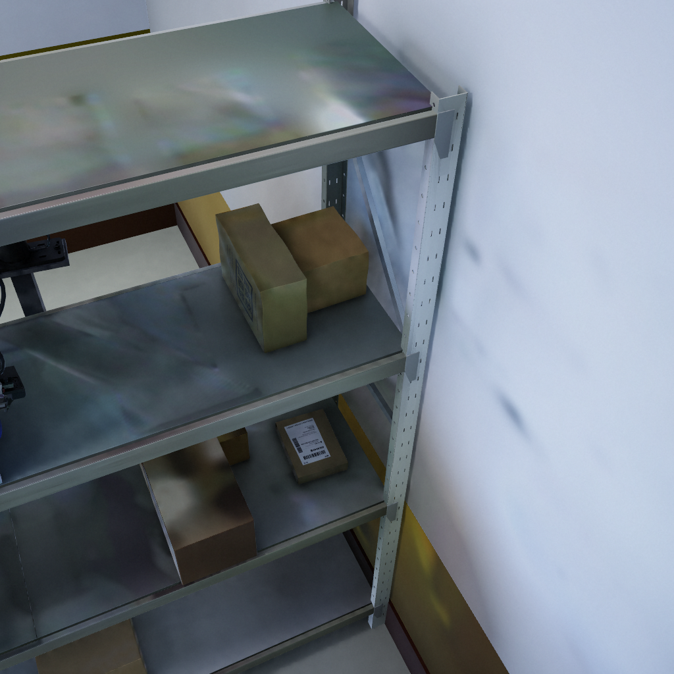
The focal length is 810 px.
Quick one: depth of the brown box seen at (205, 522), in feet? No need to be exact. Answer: 6
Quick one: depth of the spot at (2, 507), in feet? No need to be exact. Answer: 4
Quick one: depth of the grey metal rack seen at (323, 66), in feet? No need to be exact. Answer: 4
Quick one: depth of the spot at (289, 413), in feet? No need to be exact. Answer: 7
